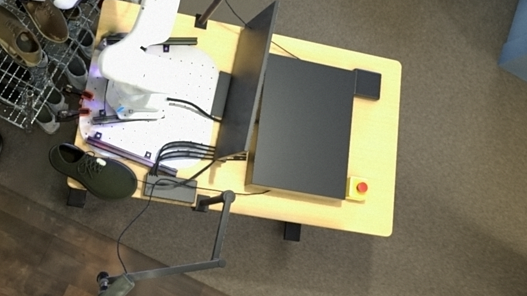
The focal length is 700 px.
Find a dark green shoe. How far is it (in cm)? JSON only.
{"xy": [76, 163], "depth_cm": 227.9}
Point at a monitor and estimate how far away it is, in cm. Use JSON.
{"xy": [244, 86], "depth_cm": 237.2}
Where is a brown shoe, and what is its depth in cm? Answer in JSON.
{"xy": [5, 22], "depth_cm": 262.6}
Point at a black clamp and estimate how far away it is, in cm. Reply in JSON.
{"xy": [64, 115], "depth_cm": 237.0}
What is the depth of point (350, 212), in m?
2.581
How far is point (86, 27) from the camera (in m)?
3.294
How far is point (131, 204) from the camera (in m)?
3.222
